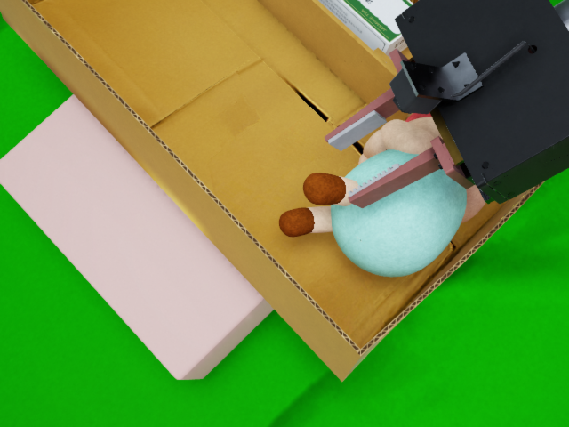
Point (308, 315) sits 530 mm from the camera.
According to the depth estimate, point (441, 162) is 444 mm from the camera.
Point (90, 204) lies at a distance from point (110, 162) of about 41 mm.
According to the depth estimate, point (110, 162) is 636 mm from the camera.
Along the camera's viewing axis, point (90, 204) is 629 mm out.
